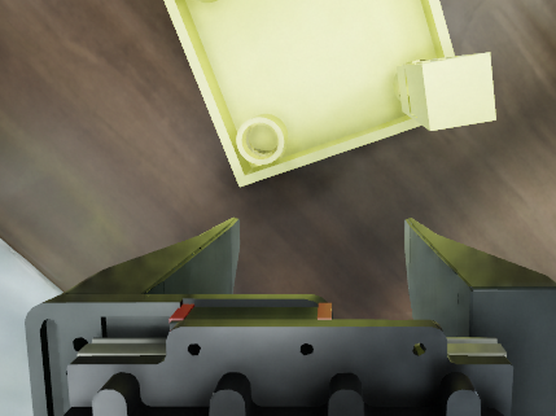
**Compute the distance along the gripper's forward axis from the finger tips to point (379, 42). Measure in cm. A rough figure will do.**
16

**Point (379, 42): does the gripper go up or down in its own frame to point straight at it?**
up

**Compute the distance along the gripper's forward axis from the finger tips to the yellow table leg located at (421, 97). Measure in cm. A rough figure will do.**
5

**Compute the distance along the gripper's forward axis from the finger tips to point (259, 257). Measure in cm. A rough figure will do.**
18

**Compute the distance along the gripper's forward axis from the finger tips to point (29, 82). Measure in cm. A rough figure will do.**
17

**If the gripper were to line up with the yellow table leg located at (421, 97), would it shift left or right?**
right

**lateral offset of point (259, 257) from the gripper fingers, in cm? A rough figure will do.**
5 to the left

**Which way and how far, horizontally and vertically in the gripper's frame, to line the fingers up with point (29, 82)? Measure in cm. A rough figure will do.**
22 to the left and 8 up

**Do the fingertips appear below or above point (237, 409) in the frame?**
above

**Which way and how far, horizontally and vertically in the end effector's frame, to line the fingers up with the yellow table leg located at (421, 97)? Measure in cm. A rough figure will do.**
5 to the right and 6 up

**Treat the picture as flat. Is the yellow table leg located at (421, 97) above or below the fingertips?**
above

